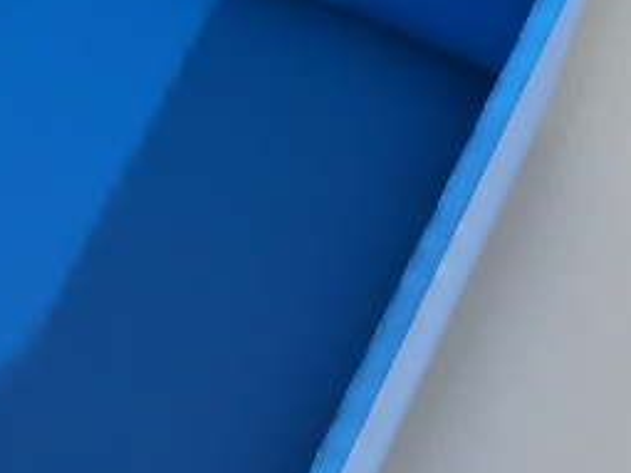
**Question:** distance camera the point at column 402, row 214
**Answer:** around 16.1 centimeters

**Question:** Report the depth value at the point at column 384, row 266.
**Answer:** around 15.9 centimeters

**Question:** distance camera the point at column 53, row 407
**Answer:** around 15.6 centimeters

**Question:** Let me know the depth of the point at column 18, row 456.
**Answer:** around 15.5 centimeters

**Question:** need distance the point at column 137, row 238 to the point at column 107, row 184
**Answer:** around 0.6 centimeters

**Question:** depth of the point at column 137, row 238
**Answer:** around 16.0 centimeters

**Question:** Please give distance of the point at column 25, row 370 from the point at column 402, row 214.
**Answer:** around 3.4 centimeters

